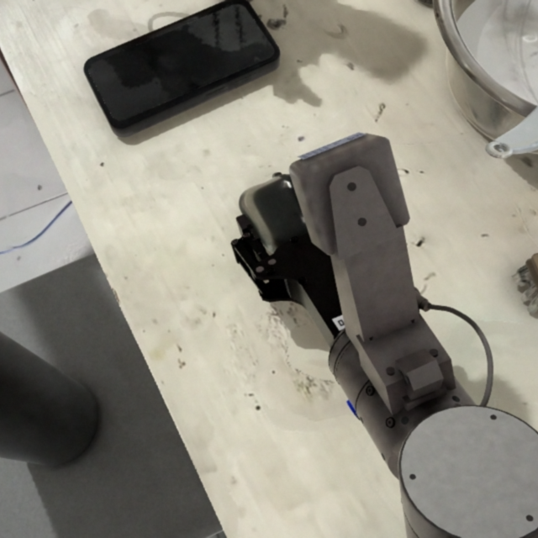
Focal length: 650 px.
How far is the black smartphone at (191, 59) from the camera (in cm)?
57.9
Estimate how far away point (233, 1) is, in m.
0.596
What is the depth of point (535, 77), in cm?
53.7
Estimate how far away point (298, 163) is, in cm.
31.5
